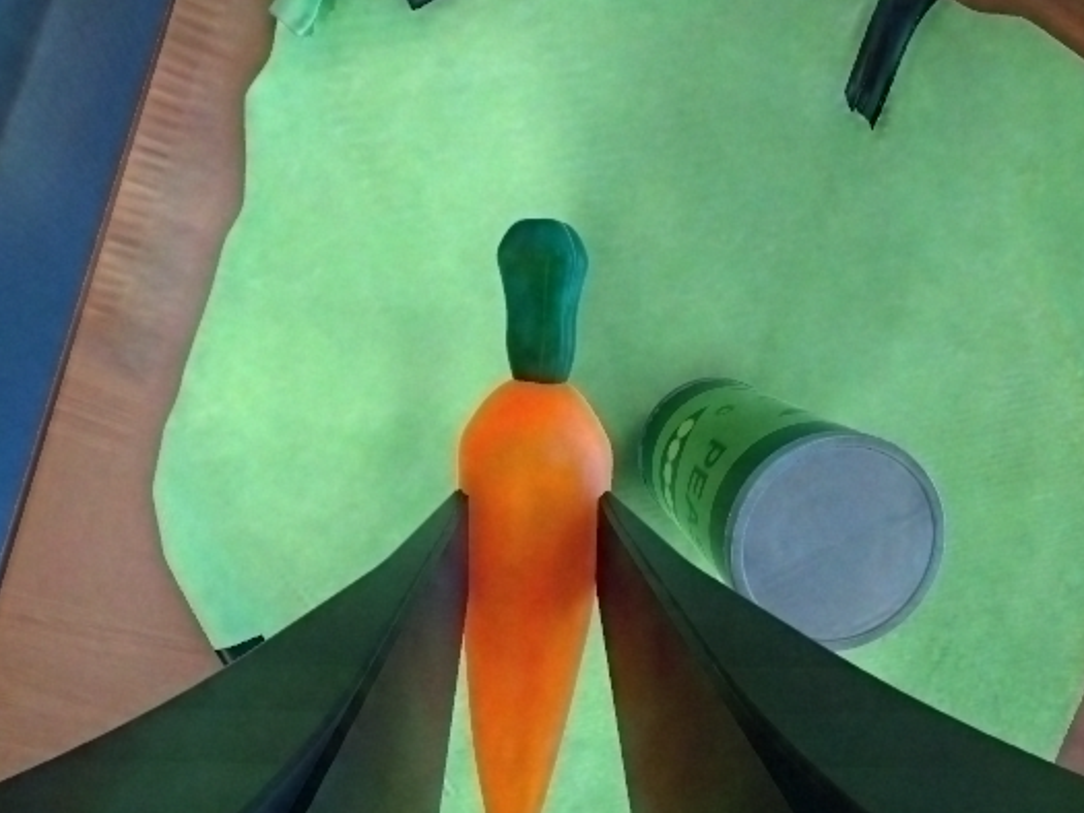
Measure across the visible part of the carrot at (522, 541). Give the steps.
Real size ≈ 2.2 cm
Endpoints: (469, 541), (596, 541)
Size in pixels = 596 - 469 = 127 px
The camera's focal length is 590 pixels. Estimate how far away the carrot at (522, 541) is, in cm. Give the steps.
Distance from the camera = focal length * real size / size in pixels = 590 * 2.2 / 127 = 10.2 cm
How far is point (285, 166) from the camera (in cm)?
15.3
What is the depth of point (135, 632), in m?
0.165
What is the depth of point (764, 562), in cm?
11.2
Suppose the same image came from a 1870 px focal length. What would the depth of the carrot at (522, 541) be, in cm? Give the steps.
Distance from the camera = focal length * real size / size in pixels = 1870 * 2.2 / 127 = 32.4 cm
